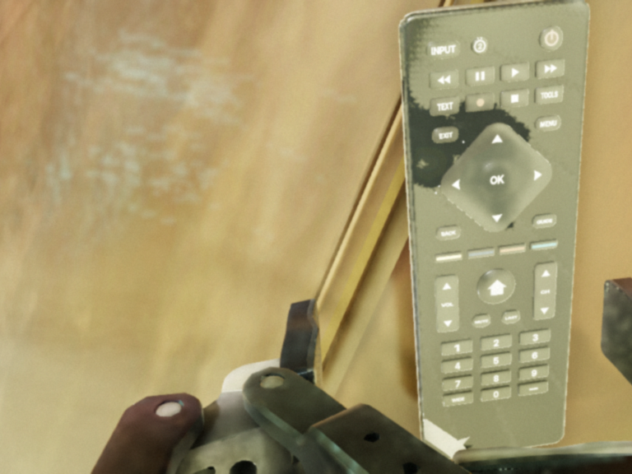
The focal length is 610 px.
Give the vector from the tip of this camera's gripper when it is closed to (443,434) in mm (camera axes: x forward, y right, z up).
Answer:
(55, 9, -53)

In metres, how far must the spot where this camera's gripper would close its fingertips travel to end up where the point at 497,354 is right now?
0.054

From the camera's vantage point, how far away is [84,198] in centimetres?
32.4

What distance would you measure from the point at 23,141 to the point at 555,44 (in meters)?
0.303

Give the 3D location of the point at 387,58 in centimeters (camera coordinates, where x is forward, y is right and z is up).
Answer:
(20.8, 2.5, 6.1)

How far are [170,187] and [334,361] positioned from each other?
0.362 feet

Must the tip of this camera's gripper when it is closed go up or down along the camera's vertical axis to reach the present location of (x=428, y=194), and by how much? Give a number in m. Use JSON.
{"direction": "up", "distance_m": 0.034}

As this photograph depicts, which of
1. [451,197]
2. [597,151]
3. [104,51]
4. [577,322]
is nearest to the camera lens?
[451,197]

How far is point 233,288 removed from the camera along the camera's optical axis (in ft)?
0.847

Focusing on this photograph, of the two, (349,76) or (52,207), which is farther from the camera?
(52,207)

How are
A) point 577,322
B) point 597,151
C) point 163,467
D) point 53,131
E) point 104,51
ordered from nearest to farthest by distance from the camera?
point 163,467 < point 597,151 < point 577,322 < point 104,51 < point 53,131

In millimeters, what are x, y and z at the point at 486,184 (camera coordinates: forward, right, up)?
(186, 53, 16)

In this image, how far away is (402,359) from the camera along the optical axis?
0.240 m

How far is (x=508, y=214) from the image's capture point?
0.623ft

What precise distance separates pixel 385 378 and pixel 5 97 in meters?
0.284

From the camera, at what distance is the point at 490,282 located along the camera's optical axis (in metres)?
0.198

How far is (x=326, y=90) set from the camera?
0.737ft

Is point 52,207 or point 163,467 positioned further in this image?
point 52,207

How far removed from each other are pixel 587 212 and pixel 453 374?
7.8cm

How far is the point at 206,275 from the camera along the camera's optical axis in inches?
10.57

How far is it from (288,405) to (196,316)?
17.5 centimetres

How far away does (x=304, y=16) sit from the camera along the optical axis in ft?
0.755

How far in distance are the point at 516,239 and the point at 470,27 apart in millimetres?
68

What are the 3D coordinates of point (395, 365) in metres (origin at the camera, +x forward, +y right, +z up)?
(0.241, 0.032, -0.051)

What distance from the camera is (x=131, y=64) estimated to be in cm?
29.6

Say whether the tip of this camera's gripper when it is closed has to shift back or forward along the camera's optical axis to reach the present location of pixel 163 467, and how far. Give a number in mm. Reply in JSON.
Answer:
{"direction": "back", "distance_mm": 74}

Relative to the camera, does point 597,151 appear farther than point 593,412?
No
